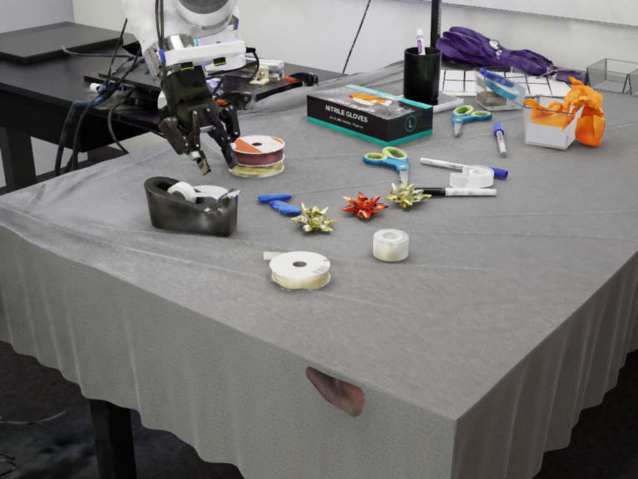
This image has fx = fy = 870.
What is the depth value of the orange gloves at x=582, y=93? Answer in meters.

roughly 1.7 metres

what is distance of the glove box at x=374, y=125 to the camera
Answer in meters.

roughly 1.7 metres

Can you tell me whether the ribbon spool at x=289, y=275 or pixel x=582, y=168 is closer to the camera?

the ribbon spool at x=289, y=275

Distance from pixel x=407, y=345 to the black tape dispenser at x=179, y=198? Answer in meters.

roughly 0.5 metres

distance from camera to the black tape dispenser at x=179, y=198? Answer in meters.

roughly 1.3 metres

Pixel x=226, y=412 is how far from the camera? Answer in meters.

roughly 1.2 metres

